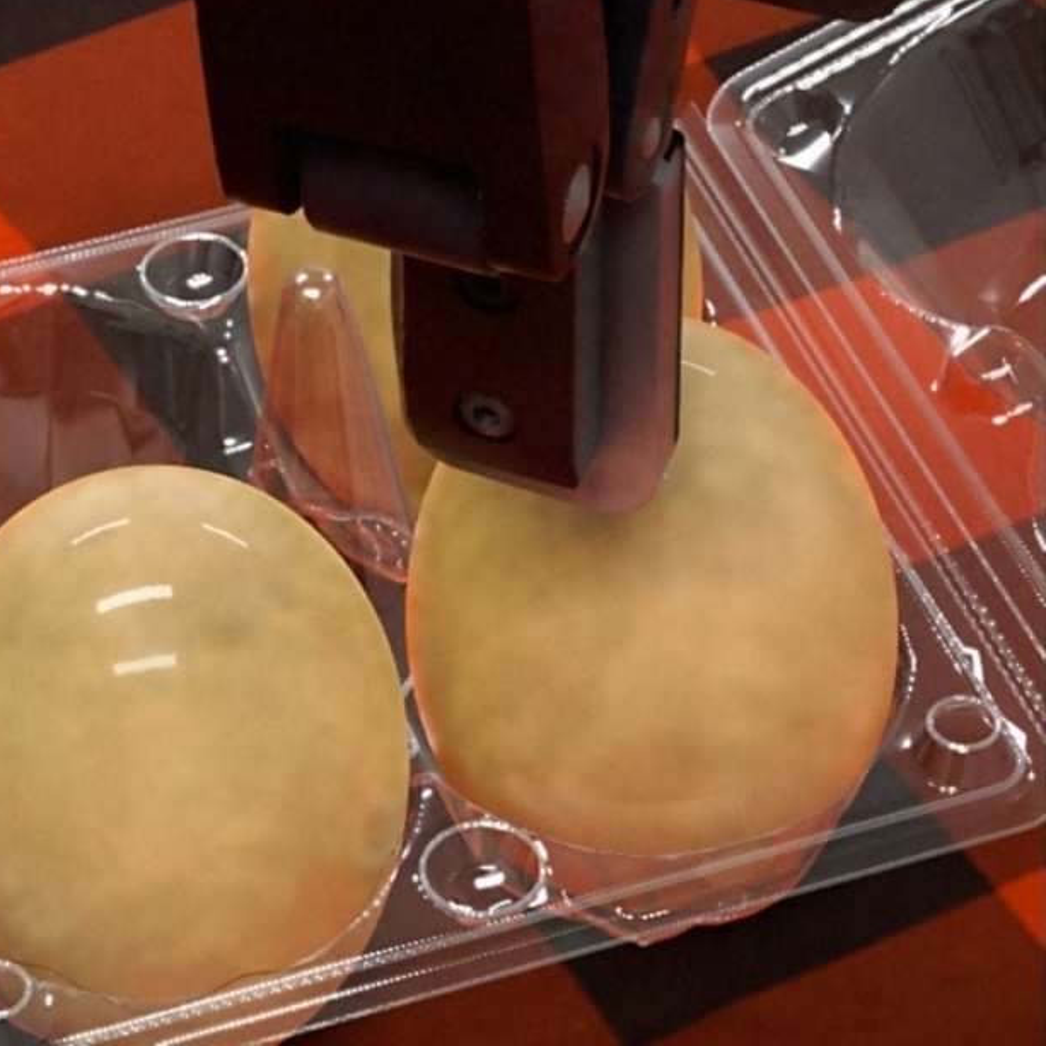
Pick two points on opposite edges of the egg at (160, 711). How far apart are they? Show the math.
Physical size: about 4.6 cm
Endpoints: (160, 465), (160, 996)
Size in pixels = 996 - 465 = 531 px
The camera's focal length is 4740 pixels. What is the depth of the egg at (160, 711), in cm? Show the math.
Distance = focal length * physical size / size in pixels = 4740 * 4.6 / 531 = 41.1 cm
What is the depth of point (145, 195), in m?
0.536
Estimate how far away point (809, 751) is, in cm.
41.9
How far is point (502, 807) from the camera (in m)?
0.426
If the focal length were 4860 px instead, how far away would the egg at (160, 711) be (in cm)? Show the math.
Distance = focal length * physical size / size in pixels = 4860 * 4.6 / 531 = 42.1 cm
